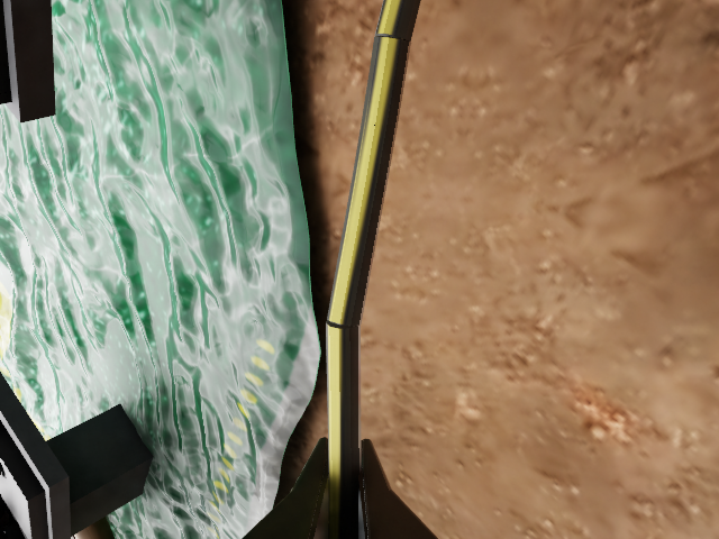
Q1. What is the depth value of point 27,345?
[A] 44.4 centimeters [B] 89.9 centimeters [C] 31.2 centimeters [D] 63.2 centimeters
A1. [D] 63.2 centimeters

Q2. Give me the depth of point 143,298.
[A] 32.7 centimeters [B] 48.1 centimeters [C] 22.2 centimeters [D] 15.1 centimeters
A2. [B] 48.1 centimeters

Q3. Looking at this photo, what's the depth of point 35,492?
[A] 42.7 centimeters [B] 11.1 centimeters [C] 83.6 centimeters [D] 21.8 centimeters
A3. [A] 42.7 centimeters

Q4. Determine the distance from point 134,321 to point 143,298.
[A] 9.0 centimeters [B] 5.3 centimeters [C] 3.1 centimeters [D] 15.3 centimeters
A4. [C] 3.1 centimeters

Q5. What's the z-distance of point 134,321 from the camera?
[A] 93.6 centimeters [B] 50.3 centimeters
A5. [B] 50.3 centimeters

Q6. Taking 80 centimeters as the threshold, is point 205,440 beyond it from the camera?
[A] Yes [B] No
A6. [B] No

